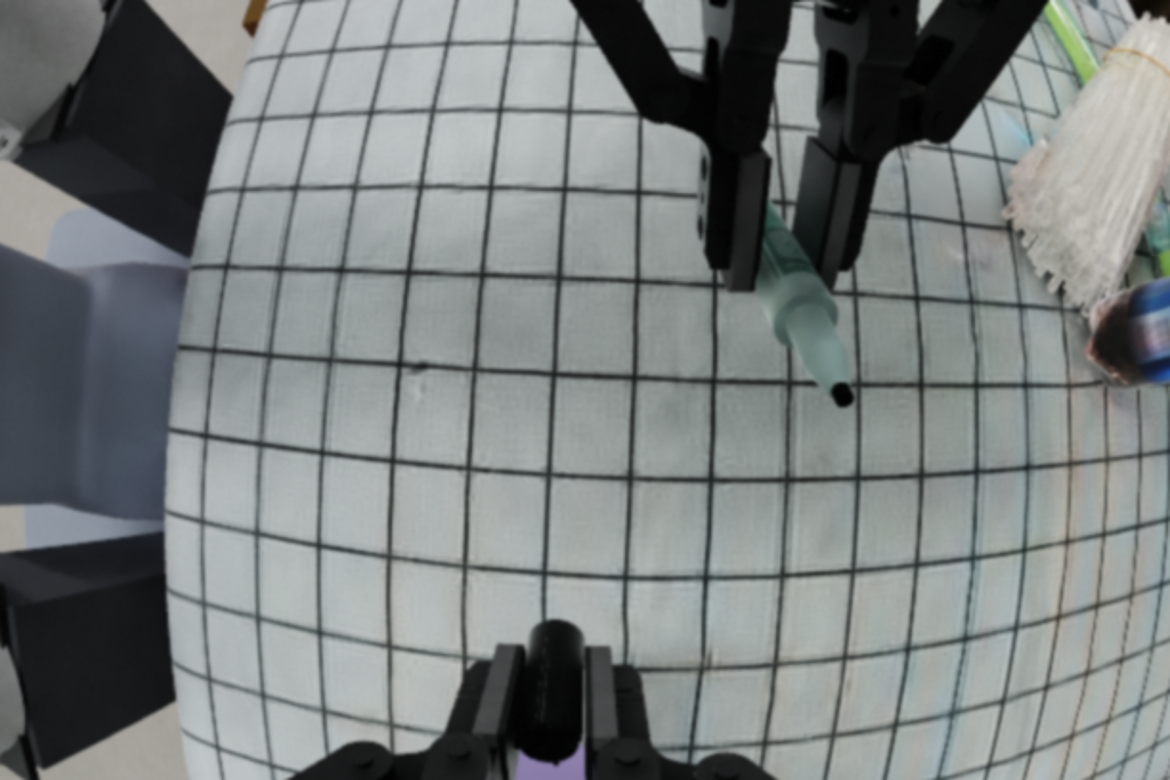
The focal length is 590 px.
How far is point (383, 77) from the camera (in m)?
0.309
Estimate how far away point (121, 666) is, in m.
0.343
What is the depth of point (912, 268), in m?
0.284
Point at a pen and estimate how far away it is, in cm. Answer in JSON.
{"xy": [782, 280], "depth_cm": 13.2}
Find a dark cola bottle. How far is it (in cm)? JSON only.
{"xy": [1146, 346], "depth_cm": 21.2}
